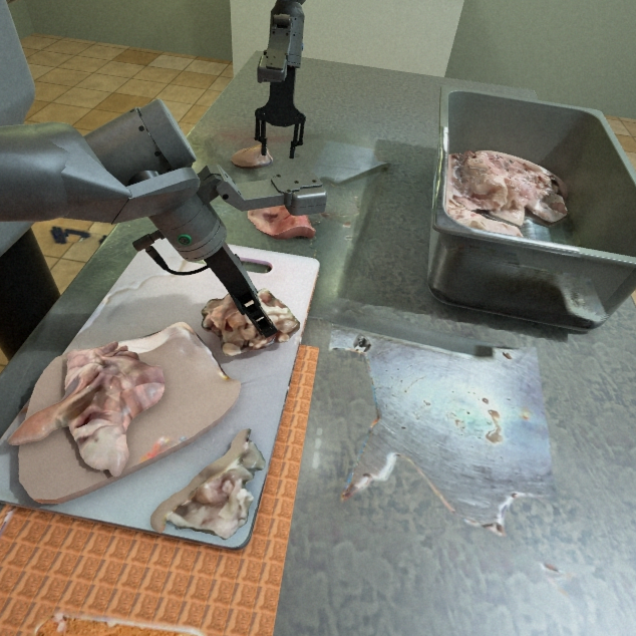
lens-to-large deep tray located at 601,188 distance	828 millimetres
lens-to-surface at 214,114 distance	1136 millimetres
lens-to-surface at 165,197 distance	382 millimetres
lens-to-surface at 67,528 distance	457 millimetres
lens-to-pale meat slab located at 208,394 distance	544 millimetres
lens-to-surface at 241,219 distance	844 millimetres
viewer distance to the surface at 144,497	474 millimetres
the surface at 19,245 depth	729 millimetres
